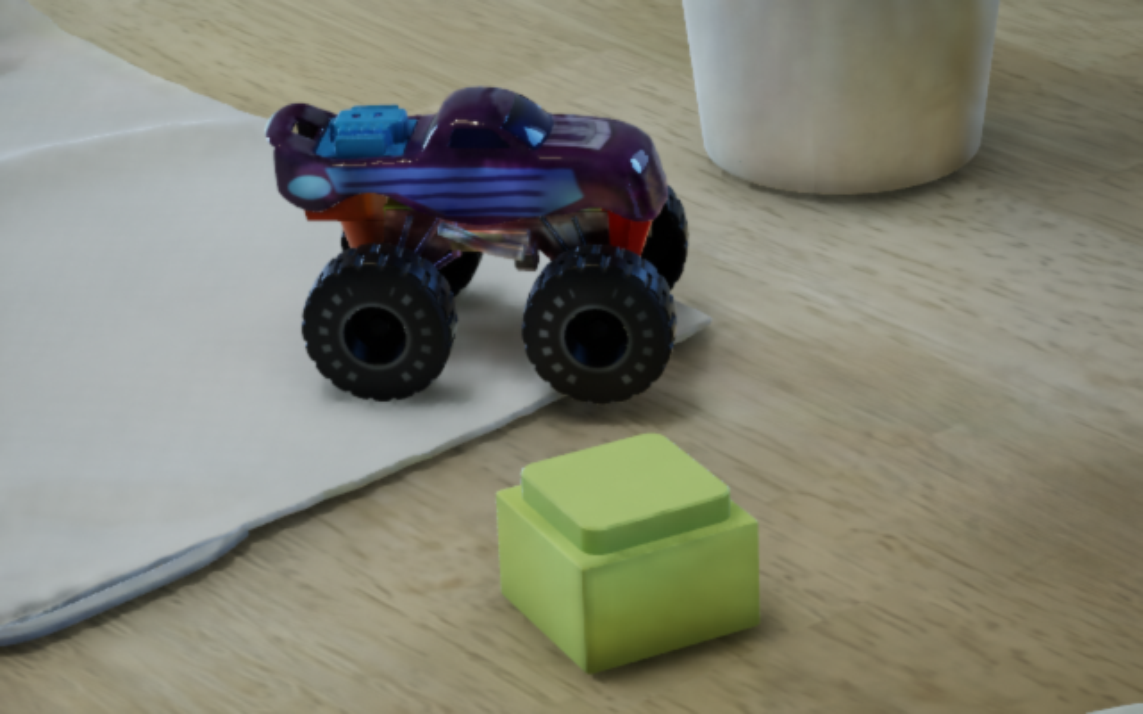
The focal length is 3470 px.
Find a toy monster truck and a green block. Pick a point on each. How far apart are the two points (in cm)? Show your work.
Toy monster truck: pixel (590, 215), depth ~ 62.9 cm
Green block: pixel (668, 532), depth ~ 54.5 cm
Offset across the image ~ 5.5 cm
Depth offset = 62.9 - 54.5 = 8.4 cm
Total distance = sqrt(offset across the image**2 + depth offset**2) = sqrt(5.5**2 + 8.4**2) = 10.0 cm
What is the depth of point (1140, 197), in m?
0.715
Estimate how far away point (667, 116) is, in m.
0.768
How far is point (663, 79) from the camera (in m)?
0.790
